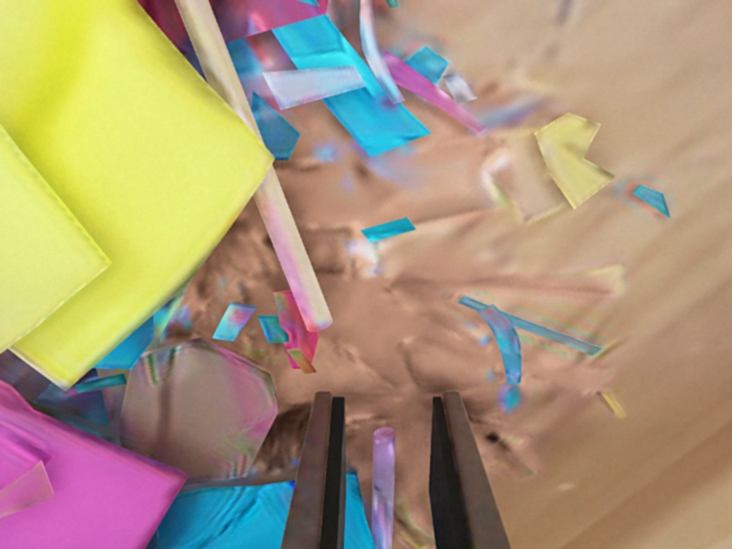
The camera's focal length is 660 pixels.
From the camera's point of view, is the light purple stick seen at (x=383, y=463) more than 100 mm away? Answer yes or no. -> Yes.
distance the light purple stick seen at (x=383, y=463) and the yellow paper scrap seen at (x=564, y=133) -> About 93 mm.
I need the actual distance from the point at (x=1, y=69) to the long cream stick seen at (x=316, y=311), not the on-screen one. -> About 70 mm.
